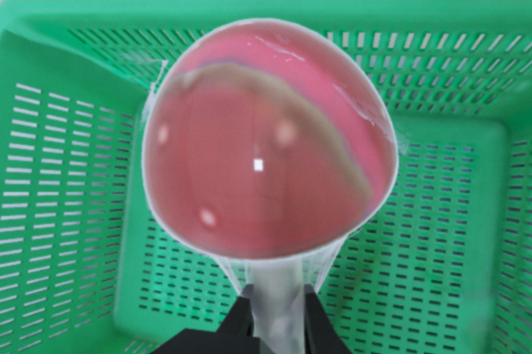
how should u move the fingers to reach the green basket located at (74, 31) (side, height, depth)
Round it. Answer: 12 centimeters to the left, then 10 centimeters up, then 10 centimeters forward
